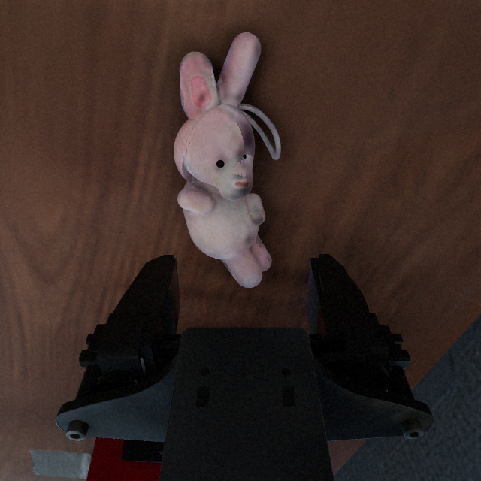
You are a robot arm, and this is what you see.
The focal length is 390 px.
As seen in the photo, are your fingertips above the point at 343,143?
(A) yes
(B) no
B
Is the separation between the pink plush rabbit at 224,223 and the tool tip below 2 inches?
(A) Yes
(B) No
A
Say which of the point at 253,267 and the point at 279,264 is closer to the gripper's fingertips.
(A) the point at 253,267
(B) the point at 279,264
A
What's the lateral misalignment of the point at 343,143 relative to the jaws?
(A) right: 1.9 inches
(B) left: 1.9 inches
A
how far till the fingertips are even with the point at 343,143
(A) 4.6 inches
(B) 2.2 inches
B
